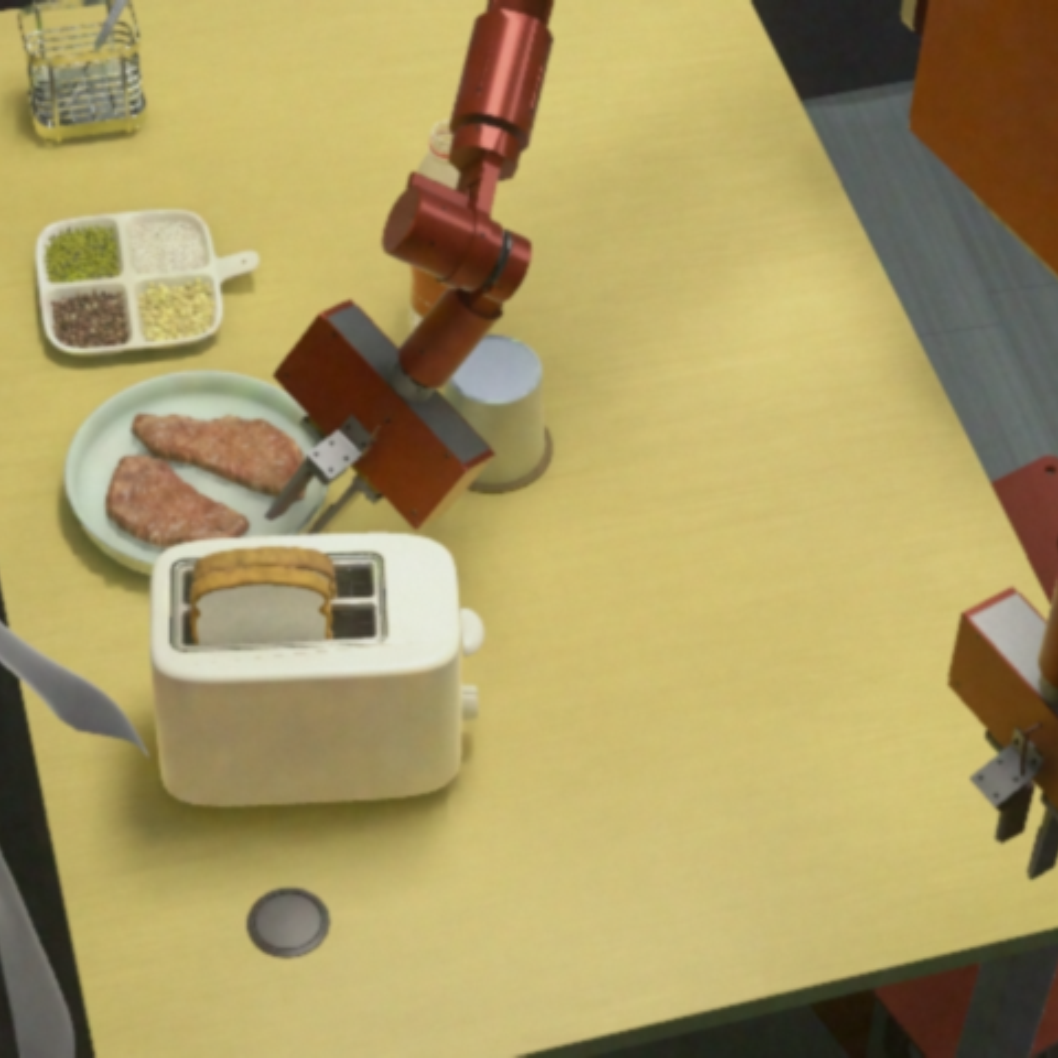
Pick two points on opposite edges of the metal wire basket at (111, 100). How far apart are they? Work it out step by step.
Real size ≈ 10.1 cm
Endpoints: (28, 74), (138, 60)
Size in pixels = sqrt((138 - 28)^2 + (74 - 60)^2) = 111 px
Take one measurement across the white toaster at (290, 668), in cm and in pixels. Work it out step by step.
Real size ≈ 21.3 cm
Endpoints: (152, 674), (460, 662)
Size in pixels = sqrt((460 - 152)^2 + (674 - 662)^2) = 308 px
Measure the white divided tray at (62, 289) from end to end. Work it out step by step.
Real size ≈ 18.2 cm
Endpoints: (40, 291), (257, 268)
Size in pixels = sqrt((257 - 40)^2 + (291 - 268)^2) = 218 px
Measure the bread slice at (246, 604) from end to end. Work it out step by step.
Real size ≈ 9.5 cm
Endpoints: (191, 607), (330, 601)
Size in pixels = sqrt((330 - 191)^2 + (607 - 601)^2) = 139 px
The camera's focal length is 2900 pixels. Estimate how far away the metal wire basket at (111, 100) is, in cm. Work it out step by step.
Depth = focal length * real size / size in pixels = 2900 * 10.1 / 111 = 263.9 cm
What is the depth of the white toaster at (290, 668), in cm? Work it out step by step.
Depth = focal length * real size / size in pixels = 2900 * 21.3 / 308 = 200.6 cm
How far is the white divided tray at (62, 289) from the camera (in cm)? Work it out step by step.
Depth = focal length * real size / size in pixels = 2900 * 18.2 / 218 = 242.1 cm
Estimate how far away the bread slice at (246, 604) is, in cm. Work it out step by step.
Depth = focal length * real size / size in pixels = 2900 * 9.5 / 139 = 198.2 cm
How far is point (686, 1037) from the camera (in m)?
2.893
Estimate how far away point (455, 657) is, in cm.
204.1
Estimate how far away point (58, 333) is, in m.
2.406
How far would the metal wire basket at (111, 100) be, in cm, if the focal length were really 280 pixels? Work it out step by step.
Depth = focal length * real size / size in pixels = 280 * 10.1 / 111 = 25.5 cm
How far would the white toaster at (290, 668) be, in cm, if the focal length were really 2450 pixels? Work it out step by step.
Depth = focal length * real size / size in pixels = 2450 * 21.3 / 308 = 169.4 cm
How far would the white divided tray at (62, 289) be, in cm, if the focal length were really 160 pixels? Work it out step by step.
Depth = focal length * real size / size in pixels = 160 * 18.2 / 218 = 13.4 cm
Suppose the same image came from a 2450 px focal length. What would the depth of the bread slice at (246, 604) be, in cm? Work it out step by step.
Depth = focal length * real size / size in pixels = 2450 * 9.5 / 139 = 167.4 cm
